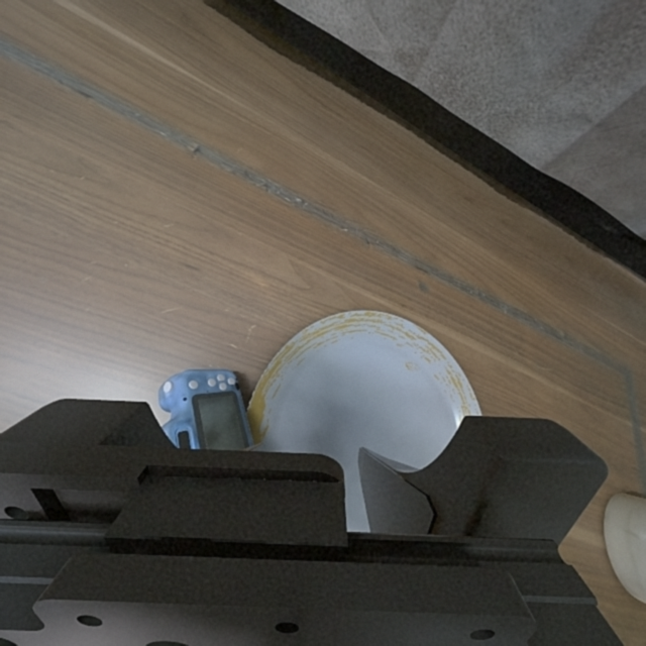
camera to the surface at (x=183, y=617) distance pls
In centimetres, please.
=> Approx. 2.4 centimeters
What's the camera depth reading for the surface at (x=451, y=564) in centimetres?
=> Approx. 3.2 centimeters
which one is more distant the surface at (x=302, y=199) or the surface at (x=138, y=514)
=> The surface at (x=302, y=199)
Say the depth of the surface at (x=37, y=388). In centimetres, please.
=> Approx. 17.6 centimeters
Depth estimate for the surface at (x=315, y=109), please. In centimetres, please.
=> Approx. 35.0 centimeters
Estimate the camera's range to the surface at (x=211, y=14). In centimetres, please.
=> Approx. 33.7 centimeters
